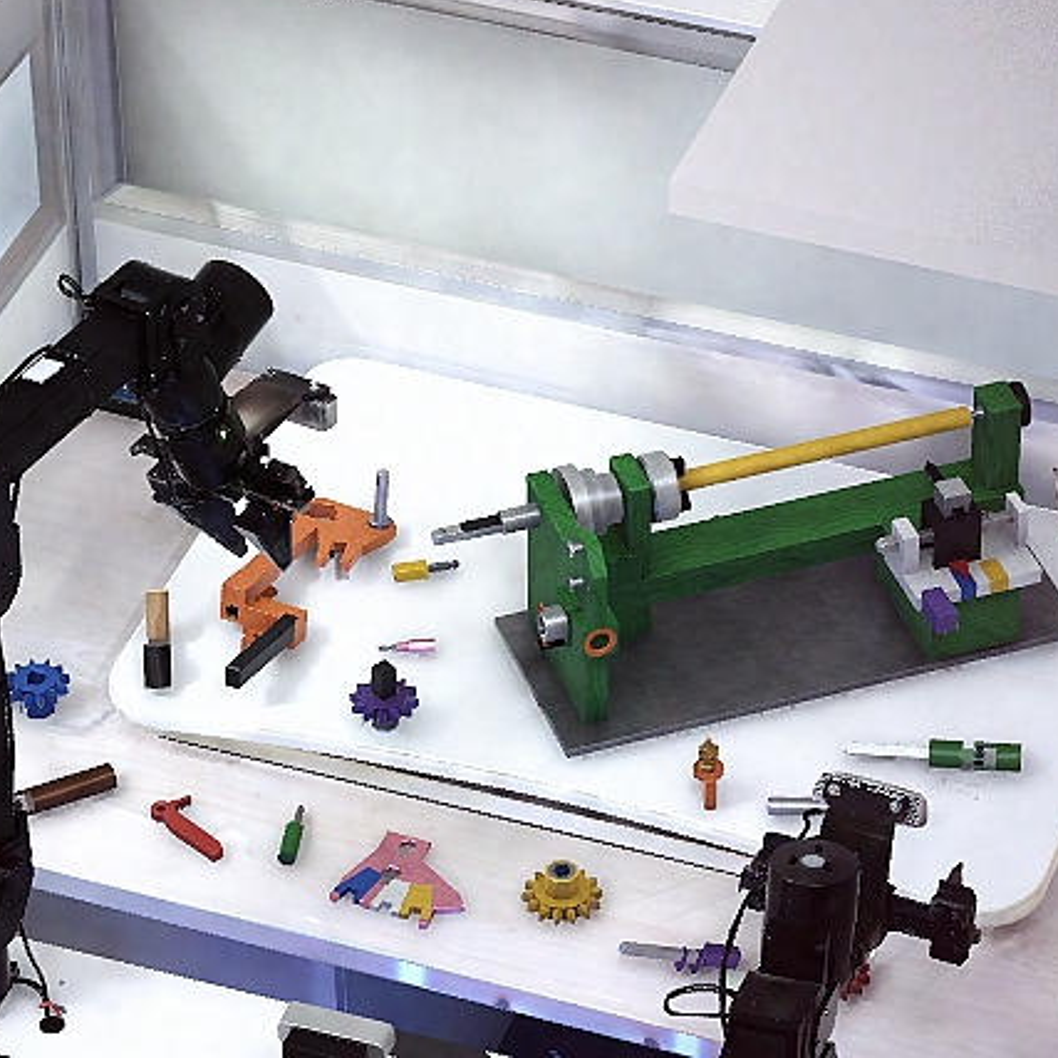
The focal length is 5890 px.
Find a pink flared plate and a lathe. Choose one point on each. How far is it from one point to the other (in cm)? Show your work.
Pink flared plate: pixel (429, 900), depth ≈ 424.4 cm
Lathe: pixel (640, 618), depth ≈ 436.0 cm
Offset across the image ≈ 25.7 cm
Depth offset = 436.0 - 424.4 = 11.6 cm
Total distance = √(offset across the image² + depth offset²) = √(25.7² + 11.6²) = 28.2 cm
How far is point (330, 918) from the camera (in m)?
4.244
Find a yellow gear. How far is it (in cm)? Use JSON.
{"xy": [568, 890], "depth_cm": 422.5}
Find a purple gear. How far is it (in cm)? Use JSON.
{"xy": [397, 702], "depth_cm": 429.3}
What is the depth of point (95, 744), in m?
4.401
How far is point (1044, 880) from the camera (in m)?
4.162
